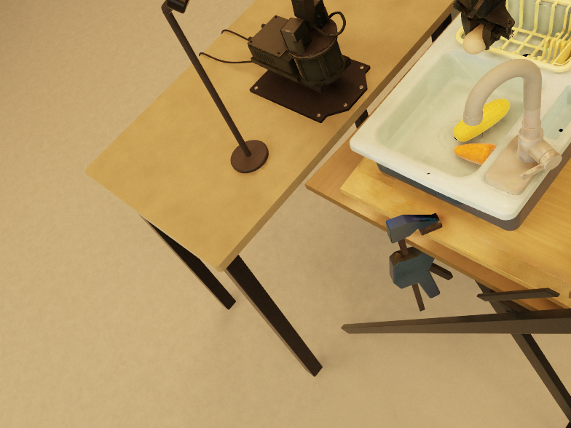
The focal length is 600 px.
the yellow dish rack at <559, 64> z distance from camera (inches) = 33.0
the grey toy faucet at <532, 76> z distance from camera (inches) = 25.6
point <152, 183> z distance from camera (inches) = 46.9
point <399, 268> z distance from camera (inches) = 35.9
